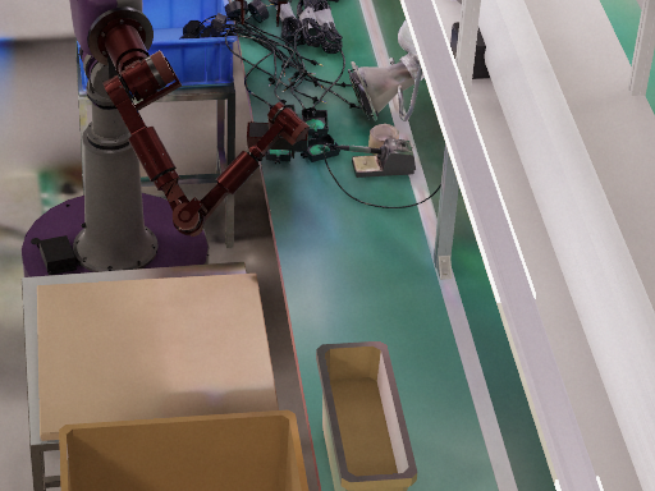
1. what is distance of the flexible tube at [386, 83] to the camera
[1] 4.97 m
[2] 10.87 m
[3] 23.79 m
[1] 4.97 m
2. Distance between the flexible tube at [386, 83] and the open container at [365, 431] please
[1] 0.30 m
[2] 0.64 m
[3] 1.37 m
[4] 2.93 m
[3] 1.37 m
3. Range to the open container at [365, 431]?
[1] 7.53 m
[2] 3.91 m
[3] 14.51 m
[4] 27.98 m
[2] 3.91 m
4. How far does the spot at pixel [548, 476] sit from the spot at pixel [117, 234]?
[1] 3.12 m
[2] 0.94 m
[3] 1.71 m
[4] 5.70 m
[3] 1.71 m
5. How far away does the spot at pixel [117, 234] sit from the point where this was shot?
[1] 3.02 m
[2] 5.20 m
[2] 5.20 m
